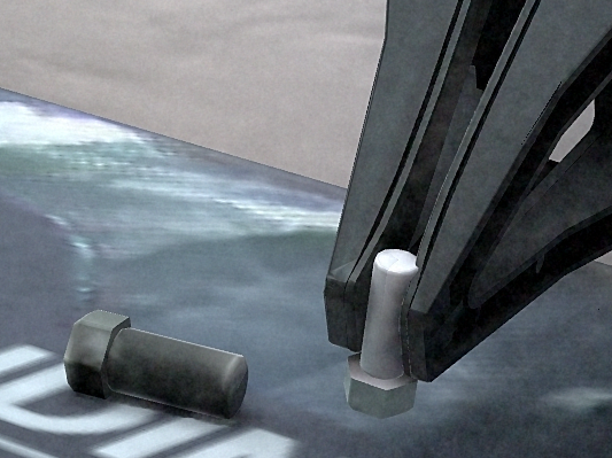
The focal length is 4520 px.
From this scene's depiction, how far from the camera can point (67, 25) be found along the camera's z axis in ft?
2.65

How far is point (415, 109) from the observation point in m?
0.58

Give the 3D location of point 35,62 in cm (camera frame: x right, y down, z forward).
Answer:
(-4.7, -2.9, 78.5)

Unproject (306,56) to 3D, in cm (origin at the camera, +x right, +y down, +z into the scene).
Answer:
(0.0, -3.0, 80.1)

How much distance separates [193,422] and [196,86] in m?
0.18

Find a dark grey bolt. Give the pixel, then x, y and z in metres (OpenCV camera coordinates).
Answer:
(129, 362), at (-0.024, 0.018, 0.611)

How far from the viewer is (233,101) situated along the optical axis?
772 millimetres

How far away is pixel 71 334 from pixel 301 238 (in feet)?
0.27

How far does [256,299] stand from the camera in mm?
659

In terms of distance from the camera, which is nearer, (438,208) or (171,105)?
(438,208)

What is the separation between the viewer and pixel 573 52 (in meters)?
0.58

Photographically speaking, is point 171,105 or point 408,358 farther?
point 171,105

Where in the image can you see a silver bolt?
(368, 373)

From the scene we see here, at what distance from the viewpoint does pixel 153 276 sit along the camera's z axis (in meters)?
0.67

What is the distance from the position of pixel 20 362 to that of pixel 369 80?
0.580 feet

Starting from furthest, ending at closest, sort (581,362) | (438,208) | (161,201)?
(161,201), (581,362), (438,208)

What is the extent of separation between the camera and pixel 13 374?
2.039ft

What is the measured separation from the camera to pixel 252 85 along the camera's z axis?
78.2cm

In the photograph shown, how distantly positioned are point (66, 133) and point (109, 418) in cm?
12.7
